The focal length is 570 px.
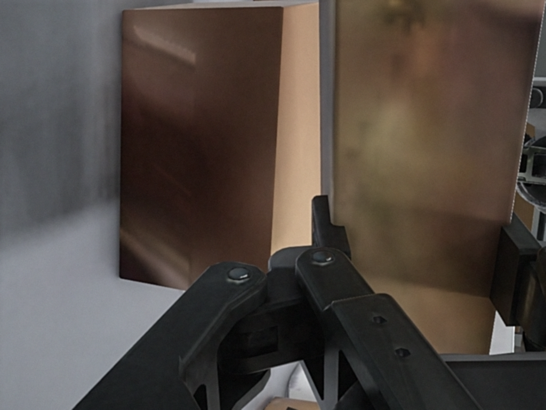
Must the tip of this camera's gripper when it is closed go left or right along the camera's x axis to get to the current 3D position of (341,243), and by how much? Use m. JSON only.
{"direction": "left", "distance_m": 0.022}

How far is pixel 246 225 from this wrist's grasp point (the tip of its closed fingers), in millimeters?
106

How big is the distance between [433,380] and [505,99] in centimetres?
7.4

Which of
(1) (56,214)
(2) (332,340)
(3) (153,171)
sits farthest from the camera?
(3) (153,171)

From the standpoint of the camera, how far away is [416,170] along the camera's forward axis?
5.41 inches

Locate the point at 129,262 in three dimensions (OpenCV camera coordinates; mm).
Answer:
(-73, 29, 292)

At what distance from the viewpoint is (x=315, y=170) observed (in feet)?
1.014

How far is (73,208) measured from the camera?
26.1 cm

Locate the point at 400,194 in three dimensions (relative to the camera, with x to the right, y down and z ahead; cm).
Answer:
(3.1, -0.3, 14.0)

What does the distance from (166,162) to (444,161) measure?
16.8cm

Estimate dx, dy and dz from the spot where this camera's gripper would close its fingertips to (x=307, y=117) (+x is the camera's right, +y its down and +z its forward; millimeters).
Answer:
(-20, -49, 117)

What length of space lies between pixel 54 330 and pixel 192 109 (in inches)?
4.64

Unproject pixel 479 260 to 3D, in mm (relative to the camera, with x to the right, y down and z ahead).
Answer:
(53, 14, 147)

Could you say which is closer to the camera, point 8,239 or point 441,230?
point 441,230

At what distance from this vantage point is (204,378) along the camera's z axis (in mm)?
101

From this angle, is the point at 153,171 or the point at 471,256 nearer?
the point at 471,256

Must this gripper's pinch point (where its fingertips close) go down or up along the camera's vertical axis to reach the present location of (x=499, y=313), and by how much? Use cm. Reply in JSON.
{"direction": "down", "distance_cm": 2.2}

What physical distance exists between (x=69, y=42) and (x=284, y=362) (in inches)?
7.30

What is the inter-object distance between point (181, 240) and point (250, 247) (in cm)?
3.7

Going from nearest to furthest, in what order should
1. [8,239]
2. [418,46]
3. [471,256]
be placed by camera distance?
[418,46] < [471,256] < [8,239]

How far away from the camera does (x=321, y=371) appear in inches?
4.86

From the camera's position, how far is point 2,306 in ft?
0.752

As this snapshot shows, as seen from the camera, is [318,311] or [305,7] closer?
[318,311]

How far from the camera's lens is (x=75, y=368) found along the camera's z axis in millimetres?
274

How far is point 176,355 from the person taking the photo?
0.095m

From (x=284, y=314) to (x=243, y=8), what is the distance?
6.80 inches

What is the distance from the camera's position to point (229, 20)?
0.839 feet
